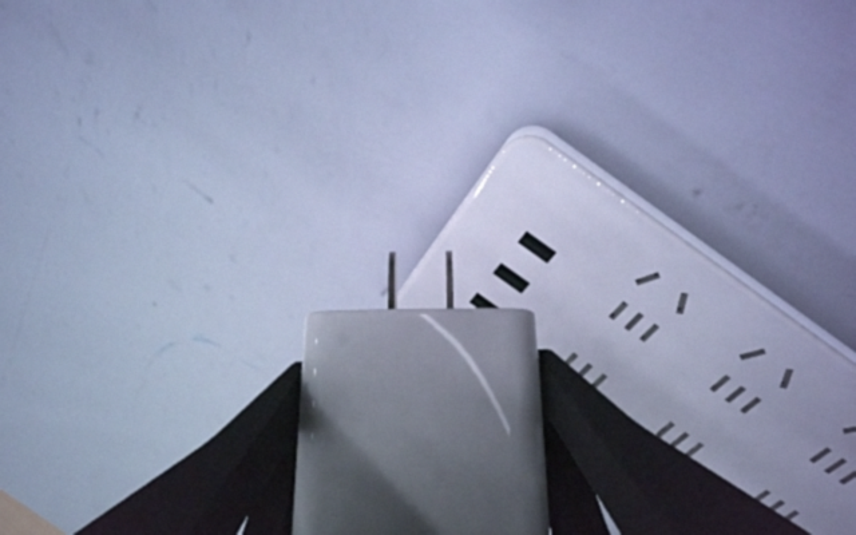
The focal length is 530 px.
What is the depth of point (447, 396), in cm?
9.9
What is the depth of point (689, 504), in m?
0.060
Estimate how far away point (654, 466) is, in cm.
6.8
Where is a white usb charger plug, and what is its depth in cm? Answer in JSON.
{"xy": [409, 385], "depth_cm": 9.9}
